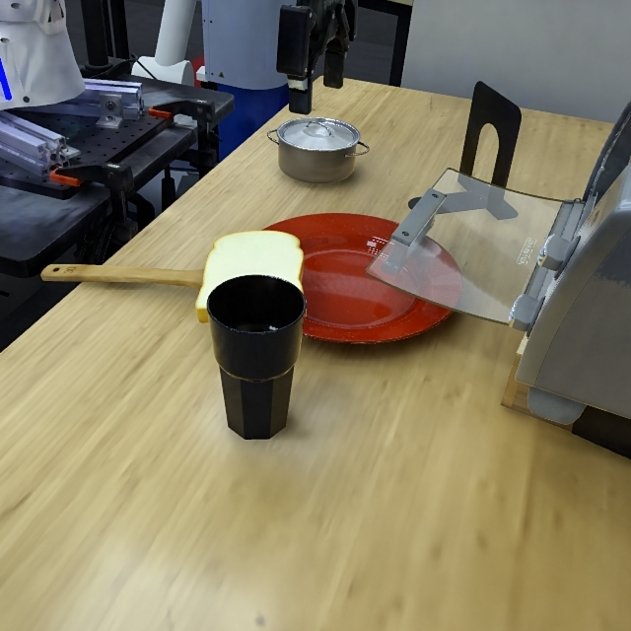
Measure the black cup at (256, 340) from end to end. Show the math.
Physical span ≈ 14.3 cm
Endpoints: (256, 274), (256, 439)
Span in the image = 439 - 274 = 165 px
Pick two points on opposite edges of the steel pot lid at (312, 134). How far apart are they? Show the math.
Physical span ≈ 12.0 cm
Endpoints: (277, 134), (359, 134)
Span in the image = 359 - 277 = 82 px
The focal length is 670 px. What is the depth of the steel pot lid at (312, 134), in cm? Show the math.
Depth = focal length * physical span / span in the image = 670 * 12.0 / 82 = 98.0 cm
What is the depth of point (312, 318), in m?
0.720
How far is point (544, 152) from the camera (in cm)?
110.4
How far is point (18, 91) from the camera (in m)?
0.898
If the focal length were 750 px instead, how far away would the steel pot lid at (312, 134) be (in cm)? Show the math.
Depth = focal length * physical span / span in the image = 750 * 12.0 / 82 = 109.8 cm
